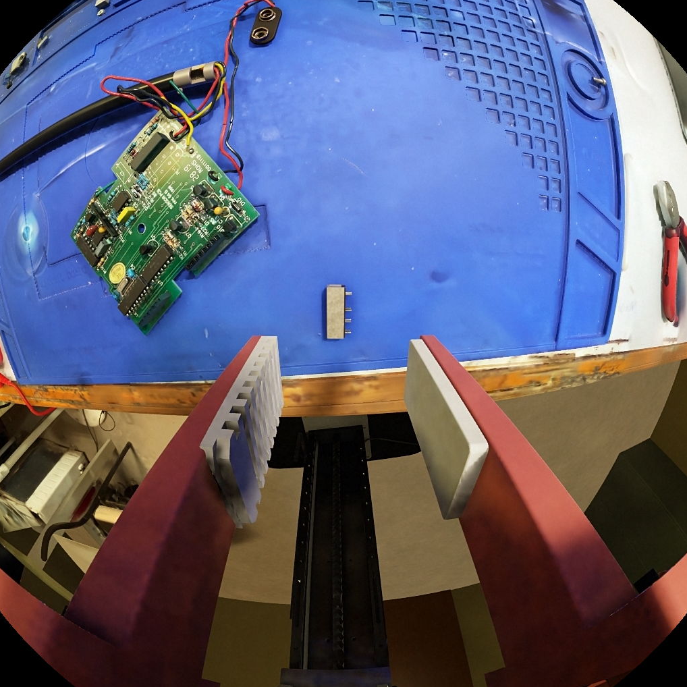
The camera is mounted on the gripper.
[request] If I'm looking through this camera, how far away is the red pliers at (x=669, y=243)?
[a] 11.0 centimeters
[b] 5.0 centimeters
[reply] [a] 11.0 centimeters
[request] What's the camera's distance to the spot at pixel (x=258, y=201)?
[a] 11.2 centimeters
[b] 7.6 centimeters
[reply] [a] 11.2 centimeters
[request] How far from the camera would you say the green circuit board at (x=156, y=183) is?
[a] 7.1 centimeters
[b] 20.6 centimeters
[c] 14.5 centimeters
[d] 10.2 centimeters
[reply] [d] 10.2 centimeters
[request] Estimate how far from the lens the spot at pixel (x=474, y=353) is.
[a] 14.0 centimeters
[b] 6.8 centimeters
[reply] [a] 14.0 centimeters
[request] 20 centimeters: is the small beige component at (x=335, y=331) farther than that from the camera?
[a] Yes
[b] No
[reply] [b] No
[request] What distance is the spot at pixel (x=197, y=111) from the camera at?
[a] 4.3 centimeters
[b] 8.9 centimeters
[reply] [b] 8.9 centimeters
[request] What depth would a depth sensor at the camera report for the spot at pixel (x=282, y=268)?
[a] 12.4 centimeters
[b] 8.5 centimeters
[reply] [a] 12.4 centimeters
